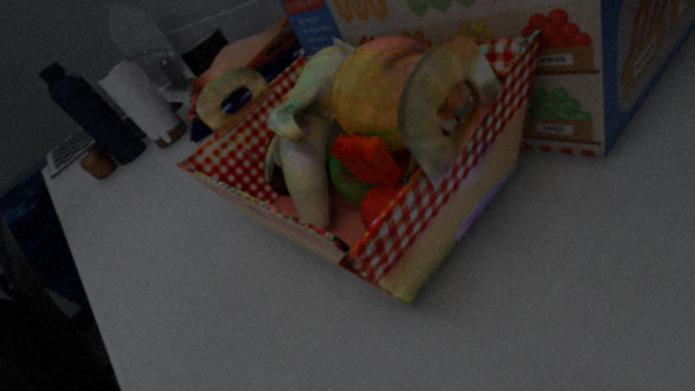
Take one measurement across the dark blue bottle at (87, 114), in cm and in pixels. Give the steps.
Physical span ~ 7.2 cm
Edges: (78, 124), (103, 99)
Span in pixels = sqrt((103 - 78)**2 + (124 - 99)**2) = 35 px
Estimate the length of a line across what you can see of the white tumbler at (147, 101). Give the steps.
Physical span ~ 7.5 cm
Edges: (129, 116), (160, 92)
Span in pixels = sqrt((160 - 129)**2 + (116 - 92)**2) = 39 px
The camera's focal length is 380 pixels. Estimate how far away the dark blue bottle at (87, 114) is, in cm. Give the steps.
Distance from the camera = focal length * physical span / span in pixels = 380 * 7.2 / 35 = 78.2 cm
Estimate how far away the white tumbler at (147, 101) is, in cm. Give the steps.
Distance from the camera = focal length * physical span / span in pixels = 380 * 7.5 / 39 = 73.1 cm
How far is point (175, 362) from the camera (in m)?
0.334
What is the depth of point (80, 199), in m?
0.828
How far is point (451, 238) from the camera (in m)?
0.263
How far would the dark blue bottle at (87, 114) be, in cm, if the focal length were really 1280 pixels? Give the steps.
Distance from the camera = focal length * physical span / span in pixels = 1280 * 7.2 / 35 = 263.3 cm
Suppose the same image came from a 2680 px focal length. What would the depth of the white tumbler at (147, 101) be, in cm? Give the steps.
Distance from the camera = focal length * physical span / span in pixels = 2680 * 7.5 / 39 = 515.4 cm
